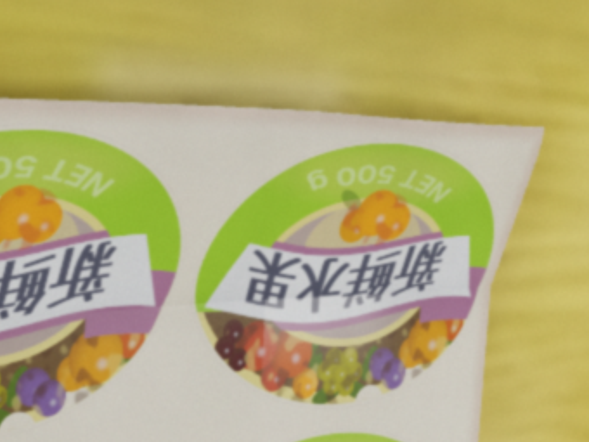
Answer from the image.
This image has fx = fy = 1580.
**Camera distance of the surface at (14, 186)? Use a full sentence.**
Along the camera's viewing axis, the surface at (14, 186) is 0.229 meters out.

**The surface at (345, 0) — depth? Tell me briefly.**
The surface at (345, 0) sits 0.286 meters from the camera.

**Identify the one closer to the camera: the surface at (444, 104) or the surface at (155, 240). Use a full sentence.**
Of the two, the surface at (444, 104) and the surface at (155, 240), the one nearest the camera is the surface at (155, 240).

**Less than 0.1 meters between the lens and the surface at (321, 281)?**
No.

